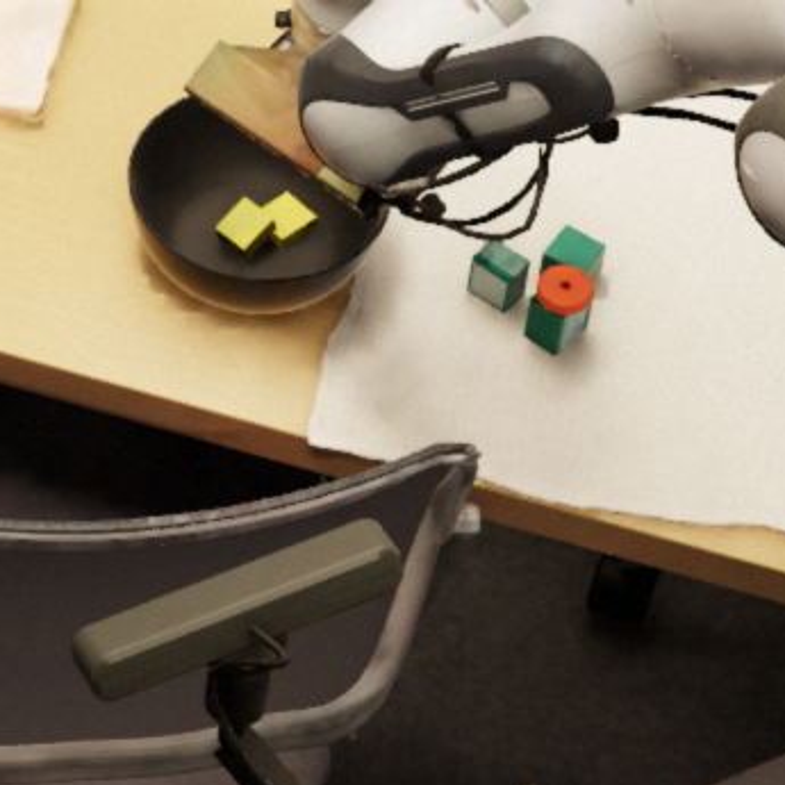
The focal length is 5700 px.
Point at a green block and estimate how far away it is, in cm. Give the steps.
Pixel: (558, 333)
Edge pixels: (525, 321), (582, 331)
Size in pixels = √((582 - 525)² + (331 - 321)²) = 58 px
True size ≈ 3.9 cm
Distance from the camera = focal length · true size / size in pixels = 5700 · 3.9 / 58 = 383.3 cm
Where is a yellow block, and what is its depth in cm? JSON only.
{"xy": [299, 221], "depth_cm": 372.8}
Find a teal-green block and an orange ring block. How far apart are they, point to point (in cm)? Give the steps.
Teal-green block: pixel (503, 269), depth ≈ 368.2 cm
Orange ring block: pixel (572, 290), depth ≈ 365.6 cm
Gap across the image ≈ 4.4 cm
Depth gap = 368.2 - 365.6 = 2.6 cm
Total distance = √(gap across the image² + depth gap²) = √(4.4² + 2.6²) = 5.1 cm
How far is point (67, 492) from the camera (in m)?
3.87
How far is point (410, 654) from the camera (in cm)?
479.7
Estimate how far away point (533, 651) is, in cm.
481.0
